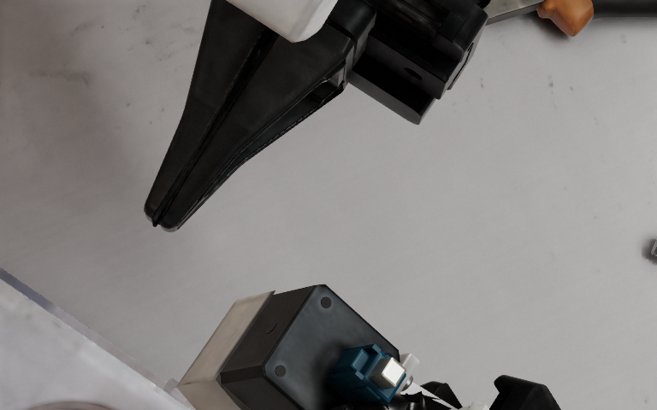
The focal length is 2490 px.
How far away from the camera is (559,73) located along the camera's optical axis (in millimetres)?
919

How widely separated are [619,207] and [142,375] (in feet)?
0.67

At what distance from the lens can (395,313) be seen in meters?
0.89

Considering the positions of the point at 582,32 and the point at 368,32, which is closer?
the point at 368,32

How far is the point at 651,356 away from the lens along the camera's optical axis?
0.90 m

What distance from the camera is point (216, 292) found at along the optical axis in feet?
2.92

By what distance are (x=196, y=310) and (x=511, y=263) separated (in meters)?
0.12

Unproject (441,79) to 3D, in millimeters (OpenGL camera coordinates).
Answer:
(34, 37, -739)

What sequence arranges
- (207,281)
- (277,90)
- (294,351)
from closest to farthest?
(294,351)
(277,90)
(207,281)

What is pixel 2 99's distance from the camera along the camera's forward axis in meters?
0.90

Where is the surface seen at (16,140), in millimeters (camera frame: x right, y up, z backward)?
(-112, 23, -896)

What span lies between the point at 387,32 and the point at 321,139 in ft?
0.47

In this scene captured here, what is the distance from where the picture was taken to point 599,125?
3.005ft

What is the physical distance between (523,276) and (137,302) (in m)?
0.14

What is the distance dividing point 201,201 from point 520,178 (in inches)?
7.44

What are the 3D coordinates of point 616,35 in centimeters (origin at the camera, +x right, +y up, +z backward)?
(10.7, 6.3, -92.4)

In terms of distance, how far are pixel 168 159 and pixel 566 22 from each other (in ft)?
0.75

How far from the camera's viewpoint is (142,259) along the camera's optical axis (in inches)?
35.05

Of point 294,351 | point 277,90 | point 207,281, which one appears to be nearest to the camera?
point 294,351

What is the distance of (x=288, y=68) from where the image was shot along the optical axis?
28.47 inches

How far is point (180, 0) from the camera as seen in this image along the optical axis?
0.91 metres

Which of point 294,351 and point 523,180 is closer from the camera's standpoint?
point 294,351

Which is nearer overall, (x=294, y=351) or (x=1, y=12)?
(x=294, y=351)
